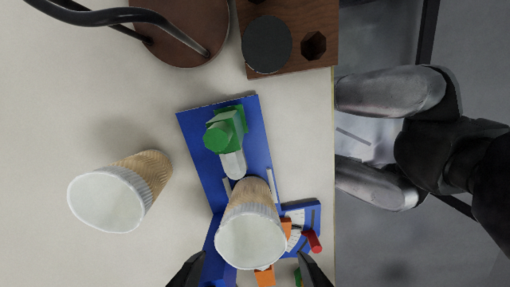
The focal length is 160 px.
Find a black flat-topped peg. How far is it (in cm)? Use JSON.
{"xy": [271, 34], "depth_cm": 12.5}
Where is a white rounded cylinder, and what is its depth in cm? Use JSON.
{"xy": [237, 162], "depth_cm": 15.2}
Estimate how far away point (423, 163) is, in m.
0.30
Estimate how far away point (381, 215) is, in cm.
124.5
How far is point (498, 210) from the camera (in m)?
0.20
